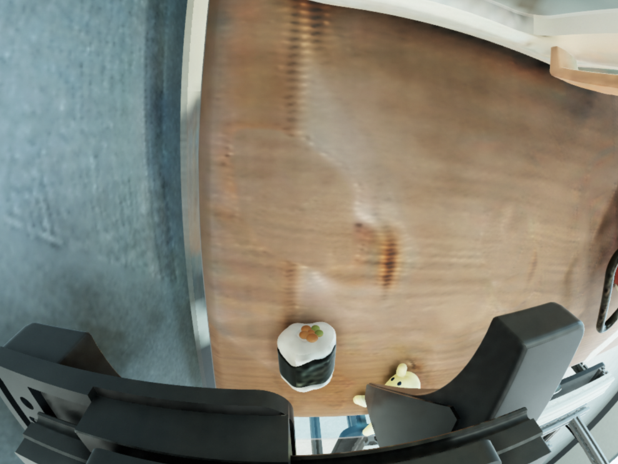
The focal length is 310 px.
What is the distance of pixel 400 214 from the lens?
155mm

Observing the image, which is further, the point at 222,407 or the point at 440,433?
the point at 440,433

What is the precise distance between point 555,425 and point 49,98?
687 millimetres

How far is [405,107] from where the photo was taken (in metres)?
0.132

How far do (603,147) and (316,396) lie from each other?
0.282 metres

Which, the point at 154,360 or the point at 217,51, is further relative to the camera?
the point at 154,360

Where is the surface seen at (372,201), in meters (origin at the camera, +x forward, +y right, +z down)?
(0.150, 0.031, -0.015)

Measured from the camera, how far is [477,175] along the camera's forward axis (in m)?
0.149

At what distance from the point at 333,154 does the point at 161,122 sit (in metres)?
0.091

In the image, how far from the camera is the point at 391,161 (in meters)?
0.142

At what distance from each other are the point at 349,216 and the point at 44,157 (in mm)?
135

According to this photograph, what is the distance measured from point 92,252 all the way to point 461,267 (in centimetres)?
19.4

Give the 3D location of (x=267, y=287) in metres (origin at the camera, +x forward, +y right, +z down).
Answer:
(0.167, -0.023, 0.031)

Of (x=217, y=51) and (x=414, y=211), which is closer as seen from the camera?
(x=217, y=51)

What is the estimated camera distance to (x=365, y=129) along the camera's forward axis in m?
0.135

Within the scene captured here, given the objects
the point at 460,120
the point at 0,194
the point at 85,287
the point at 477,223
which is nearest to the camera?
the point at 0,194

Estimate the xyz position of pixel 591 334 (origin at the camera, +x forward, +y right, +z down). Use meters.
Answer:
(0.241, 0.325, 0.124)

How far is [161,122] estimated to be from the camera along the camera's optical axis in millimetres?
142

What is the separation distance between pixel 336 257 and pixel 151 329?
11.3cm

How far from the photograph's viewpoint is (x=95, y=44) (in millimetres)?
85

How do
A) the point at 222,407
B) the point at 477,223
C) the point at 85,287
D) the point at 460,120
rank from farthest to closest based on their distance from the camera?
the point at 477,223 → the point at 460,120 → the point at 85,287 → the point at 222,407

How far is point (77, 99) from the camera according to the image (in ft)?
0.282

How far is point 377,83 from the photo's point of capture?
0.126 metres
